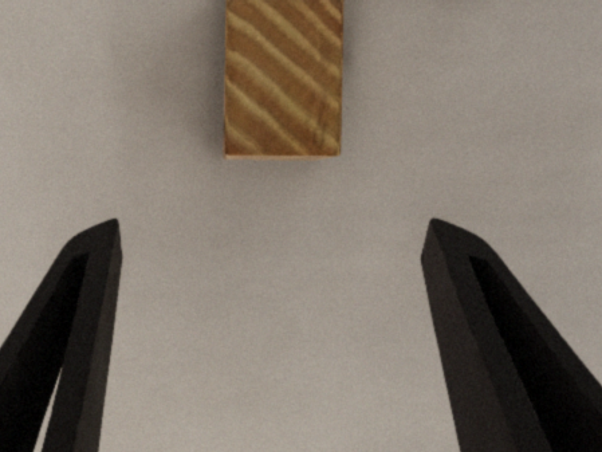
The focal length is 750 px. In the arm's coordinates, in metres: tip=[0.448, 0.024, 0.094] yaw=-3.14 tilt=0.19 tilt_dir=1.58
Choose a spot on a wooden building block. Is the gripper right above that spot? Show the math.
Wooden building block: pixel (305, 57)
Spot straight below the gripper: (264, 58)
Offset right in the image ≈ 0.008 m
Offset up in the image ≈ 0.000 m
Image right, in the arm's axes = (cos(yaw), sin(yaw)) = (cos(-3.14), sin(-3.14)) = (-1.000, -0.002)
Image up, in the arm's axes = (-sin(yaw), cos(yaw)) = (0.002, -1.000)
Move = offset right × image right + offset up × image up = 0.008 × (-1.000, -0.002) + 0.000 × (0.002, -1.000) = (-0.008, 0.000) m
Target = tip + move = (0.448, 0.024) + (-0.008, 0.000) = (0.440, 0.024) m
Length of the move = √((-0.008)² + 0.000²) = 0.008 m
Lined up (within 0.02 m)? 0.008 < 0.02, so yes
